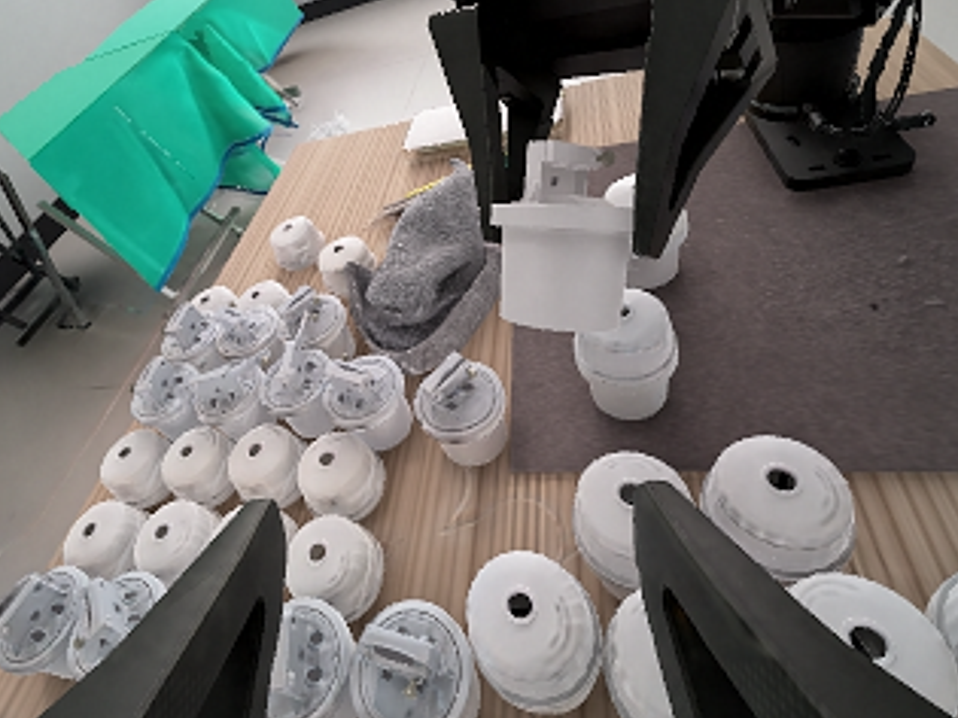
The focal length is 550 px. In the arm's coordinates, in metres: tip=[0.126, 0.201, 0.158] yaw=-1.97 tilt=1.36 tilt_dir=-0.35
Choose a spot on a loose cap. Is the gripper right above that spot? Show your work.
Loose cap: at (126, 482)
Where the gripper would land: (563, 699)
Error right in the image: about -0.248 m
Error up in the image: about 0.125 m
Image right, in the arm's axes = (cos(yaw), sin(yaw)) = (cos(-1.97), sin(-1.97)) = (-0.389, -0.921)
Image up, in the arm's axes = (-sin(yaw), cos(yaw)) = (0.921, -0.389)
Move = error right * image right + error up * image up = -0.248 * (-0.389, -0.921) + 0.125 * (0.921, -0.389) = (0.212, 0.180) m
New position = tip + move = (0.126, 0.201) + (0.212, 0.180) = (0.338, 0.381) m
Length of the move = sqrt(0.212^2 + 0.180^2) = 0.278 m
Lined up (within 0.02 m)? 0.278 >= 0.02, so no
